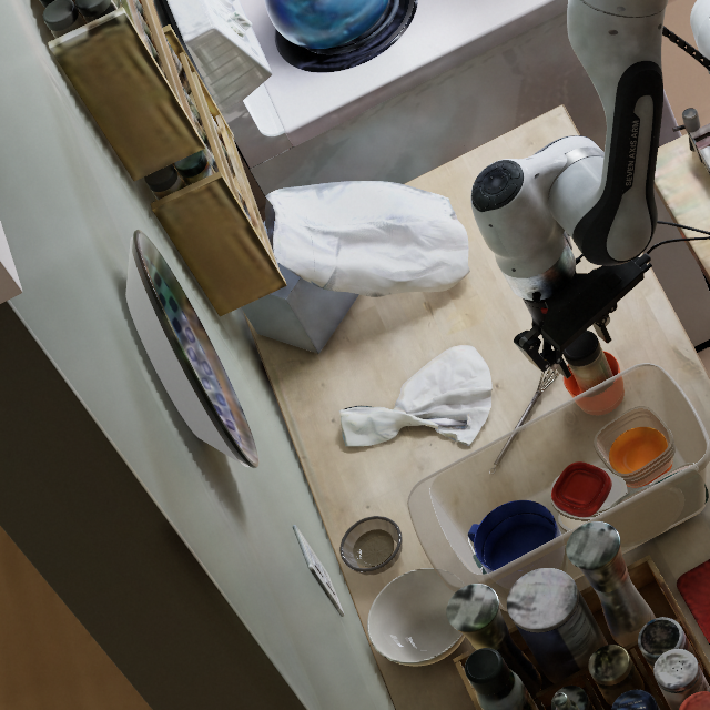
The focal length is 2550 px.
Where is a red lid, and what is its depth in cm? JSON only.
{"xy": [595, 486], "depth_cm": 312.1}
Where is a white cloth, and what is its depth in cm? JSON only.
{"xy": [399, 220], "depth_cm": 349.3}
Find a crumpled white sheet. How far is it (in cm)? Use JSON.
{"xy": [443, 396], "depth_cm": 338.8}
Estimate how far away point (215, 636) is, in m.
2.292
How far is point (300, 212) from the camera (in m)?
3.482
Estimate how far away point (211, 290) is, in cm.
332.0
